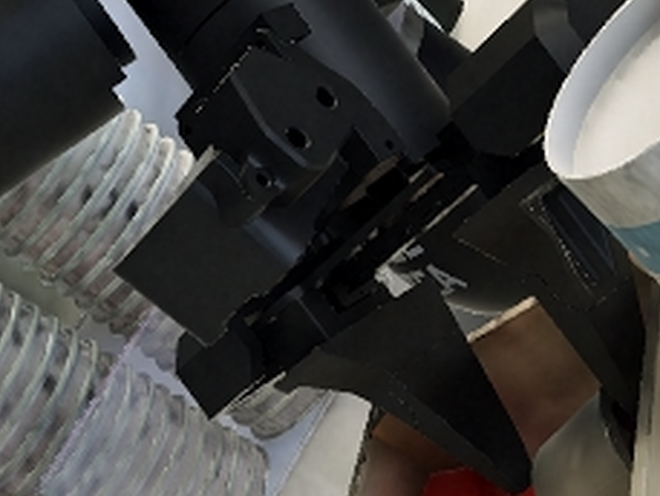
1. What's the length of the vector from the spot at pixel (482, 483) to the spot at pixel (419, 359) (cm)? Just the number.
4.4
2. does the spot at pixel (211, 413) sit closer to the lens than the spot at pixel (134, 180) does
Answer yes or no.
yes
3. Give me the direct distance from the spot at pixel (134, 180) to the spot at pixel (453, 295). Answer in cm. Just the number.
16.5
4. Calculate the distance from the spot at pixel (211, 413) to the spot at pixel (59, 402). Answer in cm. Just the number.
19.0
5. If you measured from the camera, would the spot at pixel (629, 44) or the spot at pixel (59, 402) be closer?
spot at pixel (629, 44)
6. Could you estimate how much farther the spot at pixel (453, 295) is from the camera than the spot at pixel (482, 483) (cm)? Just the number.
11.5
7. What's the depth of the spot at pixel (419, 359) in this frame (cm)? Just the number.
43.1
